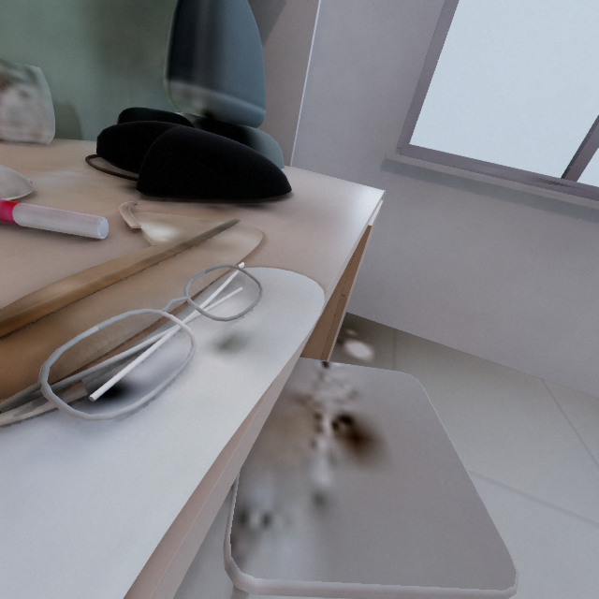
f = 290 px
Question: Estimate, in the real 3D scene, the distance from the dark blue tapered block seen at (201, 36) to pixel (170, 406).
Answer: 73.9 cm

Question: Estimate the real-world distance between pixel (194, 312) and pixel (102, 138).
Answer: 44.0 cm

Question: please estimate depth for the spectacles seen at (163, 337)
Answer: 12.9 cm

